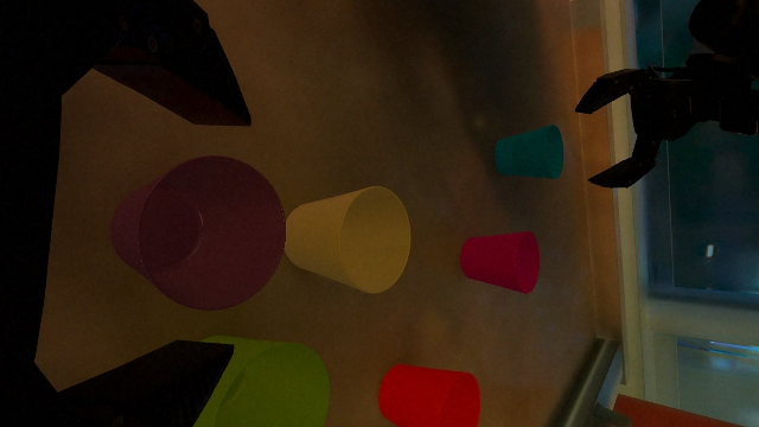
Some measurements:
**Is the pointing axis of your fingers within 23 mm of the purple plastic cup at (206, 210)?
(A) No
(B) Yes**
(A)

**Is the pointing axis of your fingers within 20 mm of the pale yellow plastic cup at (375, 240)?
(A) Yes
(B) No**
(B)

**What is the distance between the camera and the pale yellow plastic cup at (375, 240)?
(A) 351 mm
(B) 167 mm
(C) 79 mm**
(A)

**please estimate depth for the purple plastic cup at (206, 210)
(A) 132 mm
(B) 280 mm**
(B)

